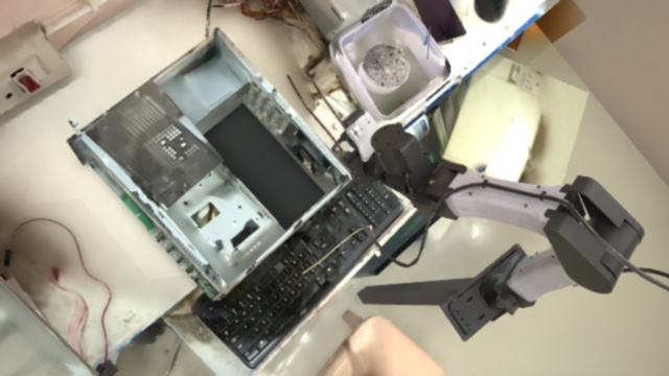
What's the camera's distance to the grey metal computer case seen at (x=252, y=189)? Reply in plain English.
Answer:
The scene depth at the grey metal computer case seen at (x=252, y=189) is 101.8cm.
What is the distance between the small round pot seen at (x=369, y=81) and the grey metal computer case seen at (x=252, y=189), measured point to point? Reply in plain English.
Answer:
A string stretched from the small round pot seen at (x=369, y=81) to the grey metal computer case seen at (x=252, y=189) would measure 30.7cm.
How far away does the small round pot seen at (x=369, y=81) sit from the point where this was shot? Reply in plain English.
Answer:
The depth of the small round pot seen at (x=369, y=81) is 108.5cm.
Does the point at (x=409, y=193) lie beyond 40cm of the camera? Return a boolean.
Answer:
True
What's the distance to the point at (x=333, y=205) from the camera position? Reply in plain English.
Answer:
Seen from the camera, the point at (x=333, y=205) lies at a depth of 114.3cm.
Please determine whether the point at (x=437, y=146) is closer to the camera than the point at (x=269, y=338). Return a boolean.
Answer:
False
